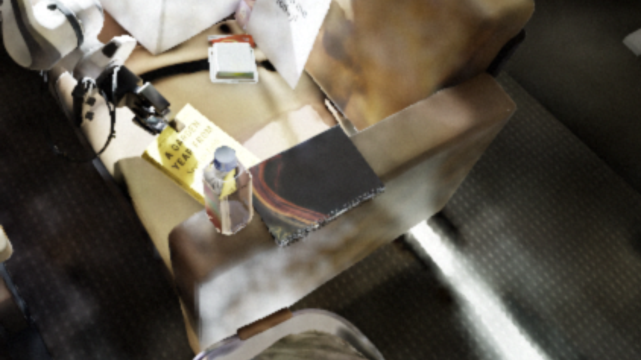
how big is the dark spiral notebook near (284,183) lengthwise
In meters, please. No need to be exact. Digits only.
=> 0.2
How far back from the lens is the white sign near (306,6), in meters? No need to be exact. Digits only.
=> 1.5
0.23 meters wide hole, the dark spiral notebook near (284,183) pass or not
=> Yes
